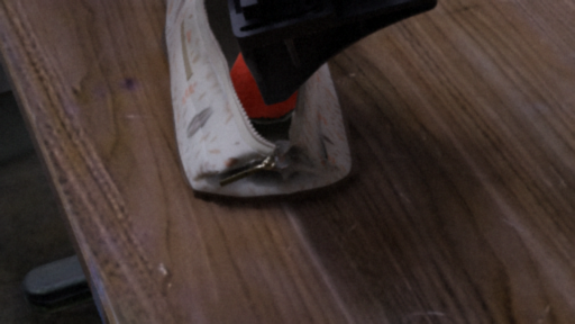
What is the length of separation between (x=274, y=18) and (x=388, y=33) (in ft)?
0.634

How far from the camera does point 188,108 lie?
0.789m

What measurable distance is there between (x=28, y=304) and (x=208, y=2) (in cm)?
105.4

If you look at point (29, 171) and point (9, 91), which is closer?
point (9, 91)

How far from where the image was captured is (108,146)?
0.799 m

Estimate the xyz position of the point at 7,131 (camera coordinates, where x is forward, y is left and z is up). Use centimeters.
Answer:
(206.8, 40.9, 4.5)

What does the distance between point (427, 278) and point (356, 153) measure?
0.101 meters

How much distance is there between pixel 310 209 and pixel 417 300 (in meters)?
0.085

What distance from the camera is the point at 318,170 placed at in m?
0.759

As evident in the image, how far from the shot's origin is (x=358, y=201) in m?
0.760

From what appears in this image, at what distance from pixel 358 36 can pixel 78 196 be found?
0.591 ft

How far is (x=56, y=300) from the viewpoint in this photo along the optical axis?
72.90 inches

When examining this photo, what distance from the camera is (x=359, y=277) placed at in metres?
0.719

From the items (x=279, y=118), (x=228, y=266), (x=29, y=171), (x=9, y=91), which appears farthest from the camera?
(x=29, y=171)

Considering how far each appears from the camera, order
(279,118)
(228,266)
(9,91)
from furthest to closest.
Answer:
1. (9,91)
2. (279,118)
3. (228,266)

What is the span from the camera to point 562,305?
0.701 meters

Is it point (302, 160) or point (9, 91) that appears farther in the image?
point (9, 91)

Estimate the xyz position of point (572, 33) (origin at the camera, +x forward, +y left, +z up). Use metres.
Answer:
(0.866, -0.174, 0.079)

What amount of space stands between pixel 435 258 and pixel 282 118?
0.127 m

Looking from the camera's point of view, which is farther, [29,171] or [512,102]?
[29,171]

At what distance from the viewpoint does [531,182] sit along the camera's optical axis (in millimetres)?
768

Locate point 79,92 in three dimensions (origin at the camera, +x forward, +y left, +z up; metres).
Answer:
(0.836, 0.123, 0.041)

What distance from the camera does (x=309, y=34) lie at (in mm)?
721
